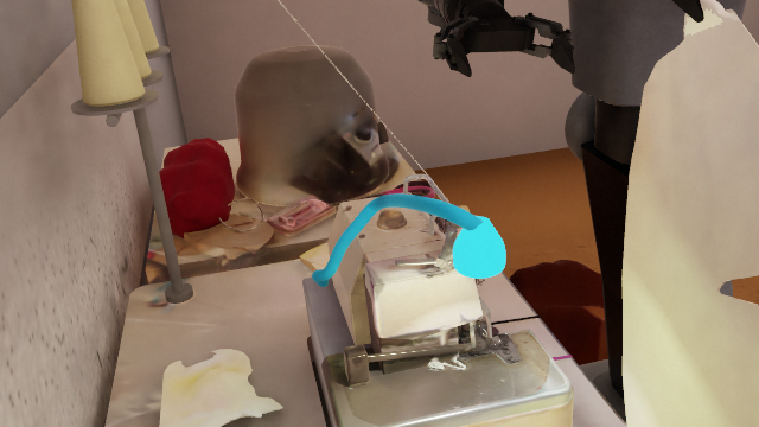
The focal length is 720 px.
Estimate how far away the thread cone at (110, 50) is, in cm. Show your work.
Physical span ≈ 5.2 cm
Edge pixels: (77, 54), (130, 48)
Apparent span = √((130 − 77)² + (54 − 48)²) = 53 px
Distance = focal length × physical span / apparent span = 720 × 5.2 / 53 = 70.6 cm
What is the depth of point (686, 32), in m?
0.508
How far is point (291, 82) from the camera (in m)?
1.253
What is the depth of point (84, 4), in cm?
71.0
